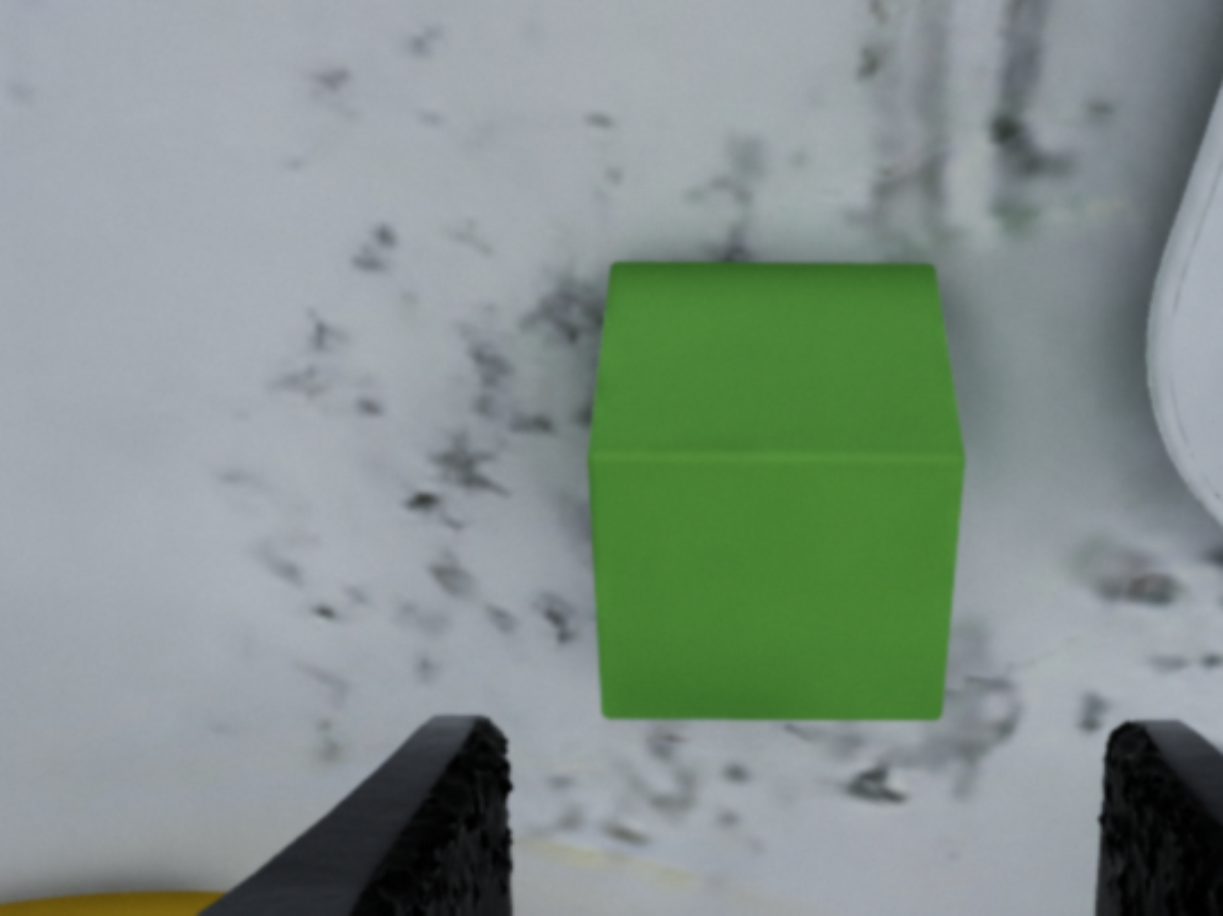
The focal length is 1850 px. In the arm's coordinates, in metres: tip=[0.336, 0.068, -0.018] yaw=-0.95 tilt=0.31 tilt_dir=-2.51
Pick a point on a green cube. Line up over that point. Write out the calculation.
Green cube: at (843, 502)
Going straight down, the gripper lands at: (794, 574)
Gap right in the image: about 0.004 m
Gap up in the image: about 0.008 m
Image right, in the arm's axes = (cos(yaw), sin(yaw)) = (cos(-0.95), sin(-0.95)) = (0.582, -0.813)
Image up, in the arm's axes = (-sin(yaw), cos(yaw)) = (0.813, 0.582)
Move = gap right * image right + gap up * image up = 0.004 * (0.582, -0.813) + 0.008 * (0.813, 0.582) = (0.009, 0.001) m
Goal = tip + move = (0.336, 0.068) + (0.009, 0.001) = (0.345, 0.069) m
Distance to move = sqrt(0.009^2 + 0.001^2) = 0.009 m
Already lined up (within 0.02 m)? 0.009 < 0.02, so yes
